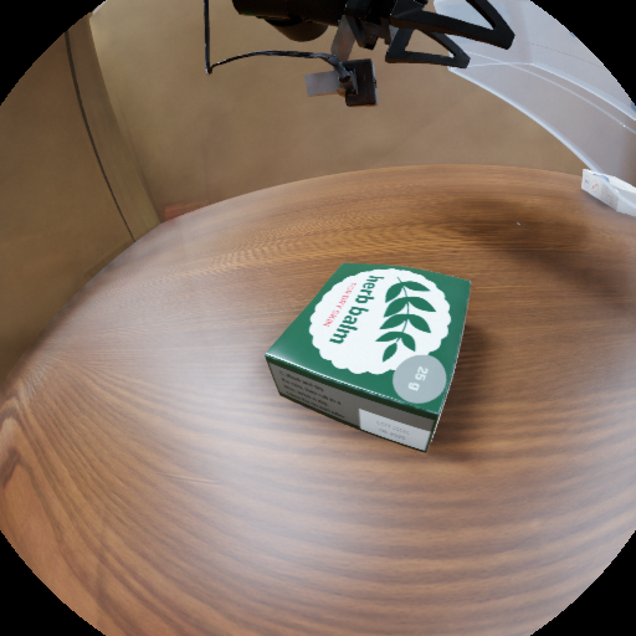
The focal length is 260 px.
Question: Is the small dark green box at (355,333) further away from the camera than pixel (208,95)?
Answer: no

Question: Is pixel (355,516) further away from the camera than pixel (468,183)?
Answer: no

Question: Is pixel (478,416) further away from the camera than pixel (280,159)?
Answer: no

Question: Is pixel (203,280) further away from the camera than pixel (63,226)?
Answer: no

Question: Can you estimate how far pixel (468,183) is from the small dark green box at (355,333), in inches? Roughly is fine.
Answer: It comes to 14 inches.

Question: Give the 3D distance separating pixel (208,95) and pixel (203,280). Give it in inches. Roughly is fine.
Answer: Roughly 19 inches in a straight line.

